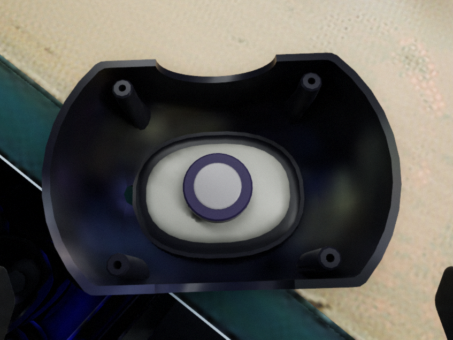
The gap between the jaw tips and the black speaker half shell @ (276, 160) is about 56 mm.
Along where the gripper points, the separation between its tips and point (34, 16) is 100 mm.
The in-plane displacement between the gripper axis and point (34, 16) amounts to 68 mm to the left and 36 mm up.
